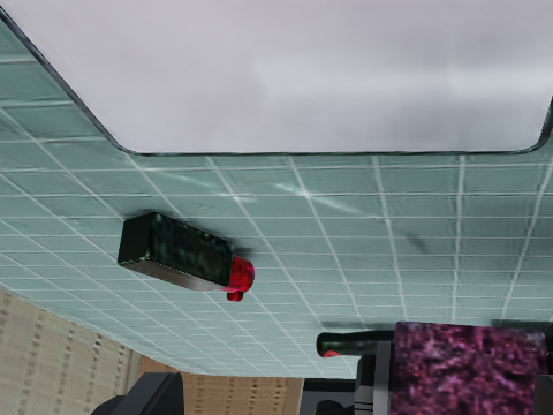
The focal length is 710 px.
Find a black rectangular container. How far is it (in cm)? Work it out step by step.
Location: (192, 261)
Opposite edges: (122, 233), (254, 277)
Size in pixels = √((254 - 122)² + (277 - 233)²) = 139 px
Physical size ≈ 10.7 cm
Distance from the camera = focal length · physical size / size in pixels = 710 · 10.7 / 139 = 54.7 cm
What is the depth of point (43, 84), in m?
0.339
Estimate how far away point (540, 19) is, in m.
0.265
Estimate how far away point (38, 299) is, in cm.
74.4
